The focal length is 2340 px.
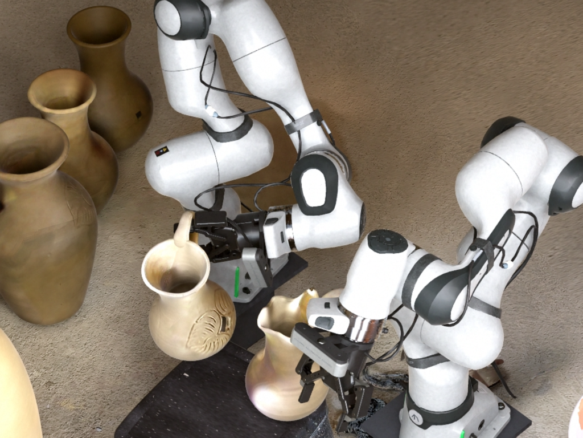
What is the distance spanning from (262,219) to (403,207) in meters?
0.909

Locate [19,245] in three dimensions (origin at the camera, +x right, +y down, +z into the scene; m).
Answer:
(-0.553, 0.054, 4.761)

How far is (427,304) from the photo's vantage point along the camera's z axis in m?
3.882

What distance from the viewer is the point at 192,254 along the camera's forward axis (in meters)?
4.342

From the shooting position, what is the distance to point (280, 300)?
429.0 centimetres

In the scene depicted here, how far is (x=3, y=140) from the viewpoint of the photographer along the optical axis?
15.662 ft

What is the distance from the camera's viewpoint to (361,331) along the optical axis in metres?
3.886

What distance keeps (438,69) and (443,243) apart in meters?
0.579

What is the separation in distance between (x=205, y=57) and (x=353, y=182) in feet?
3.165

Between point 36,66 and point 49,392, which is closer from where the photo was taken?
point 49,392

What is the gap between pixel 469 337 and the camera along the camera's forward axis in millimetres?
4141

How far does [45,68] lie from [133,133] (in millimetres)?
418

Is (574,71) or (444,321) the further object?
(574,71)

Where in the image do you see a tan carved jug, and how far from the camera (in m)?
[185,304], 4.338 m

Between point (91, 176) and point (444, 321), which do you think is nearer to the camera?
point (444, 321)

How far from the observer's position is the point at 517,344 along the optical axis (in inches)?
193.03

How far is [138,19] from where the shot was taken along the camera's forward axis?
5.701m

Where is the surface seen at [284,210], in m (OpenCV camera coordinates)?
(-0.012, -0.016, 4.349)
